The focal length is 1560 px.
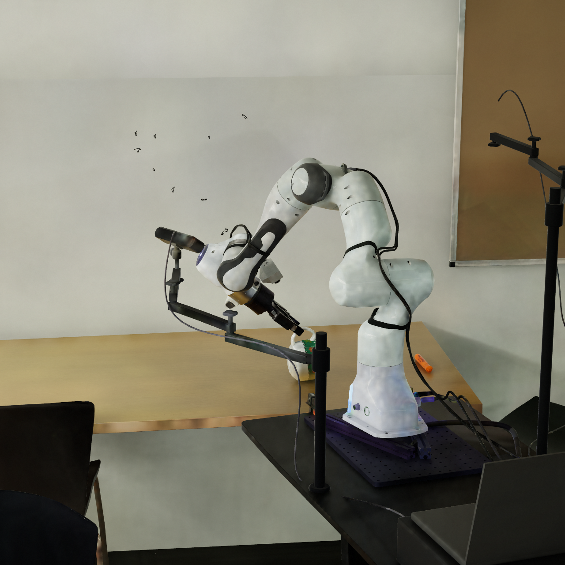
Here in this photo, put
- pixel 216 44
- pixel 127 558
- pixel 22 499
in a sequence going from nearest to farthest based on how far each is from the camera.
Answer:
pixel 22 499, pixel 216 44, pixel 127 558

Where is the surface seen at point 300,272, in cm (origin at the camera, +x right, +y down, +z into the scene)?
(5.5, -3.0, 476.6)

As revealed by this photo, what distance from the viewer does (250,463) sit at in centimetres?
491.2

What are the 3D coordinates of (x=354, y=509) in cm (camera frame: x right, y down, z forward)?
(15.5, 48.9, 335.6)

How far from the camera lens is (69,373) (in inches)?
173.00

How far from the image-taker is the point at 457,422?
379.8cm

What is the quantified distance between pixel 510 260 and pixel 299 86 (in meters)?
0.86

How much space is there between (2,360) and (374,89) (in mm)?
1358

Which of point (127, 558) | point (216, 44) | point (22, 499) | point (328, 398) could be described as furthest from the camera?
point (127, 558)

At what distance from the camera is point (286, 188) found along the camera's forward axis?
394.6 centimetres

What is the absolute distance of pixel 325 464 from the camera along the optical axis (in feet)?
11.28

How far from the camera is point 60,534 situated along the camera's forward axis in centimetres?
327.9

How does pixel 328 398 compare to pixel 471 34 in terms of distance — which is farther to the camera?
pixel 471 34

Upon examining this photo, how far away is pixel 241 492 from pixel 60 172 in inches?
46.16

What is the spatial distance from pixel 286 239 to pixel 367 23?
69.2 cm

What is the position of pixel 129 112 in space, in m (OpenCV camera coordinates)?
(-0.449, -0.500, 4.569)

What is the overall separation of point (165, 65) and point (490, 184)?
1.05 meters

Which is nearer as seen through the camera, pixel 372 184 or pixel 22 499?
pixel 22 499

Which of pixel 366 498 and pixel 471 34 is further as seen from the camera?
pixel 471 34

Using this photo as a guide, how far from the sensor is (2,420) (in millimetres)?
3838

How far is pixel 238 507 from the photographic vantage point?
4947mm

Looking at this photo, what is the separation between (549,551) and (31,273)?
2.21 meters

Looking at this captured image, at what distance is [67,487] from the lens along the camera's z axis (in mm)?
3956
